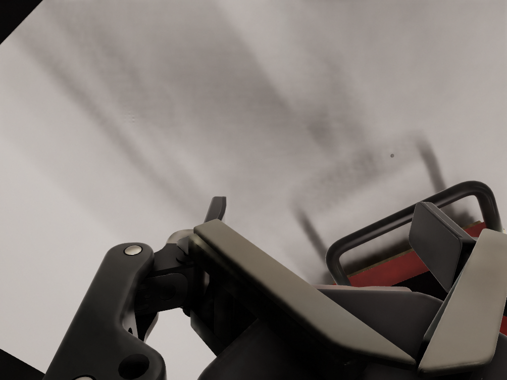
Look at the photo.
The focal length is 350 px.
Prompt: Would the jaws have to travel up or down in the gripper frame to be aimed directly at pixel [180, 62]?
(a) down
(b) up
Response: b

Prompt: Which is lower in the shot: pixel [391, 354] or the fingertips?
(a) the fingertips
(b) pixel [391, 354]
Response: b

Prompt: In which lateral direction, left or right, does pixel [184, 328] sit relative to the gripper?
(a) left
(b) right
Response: a

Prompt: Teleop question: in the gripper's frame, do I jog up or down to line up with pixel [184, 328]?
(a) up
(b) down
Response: b

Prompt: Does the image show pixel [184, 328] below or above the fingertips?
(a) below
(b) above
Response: a

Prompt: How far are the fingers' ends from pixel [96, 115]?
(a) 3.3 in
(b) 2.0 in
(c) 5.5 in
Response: c

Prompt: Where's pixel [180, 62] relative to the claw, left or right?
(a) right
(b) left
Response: b

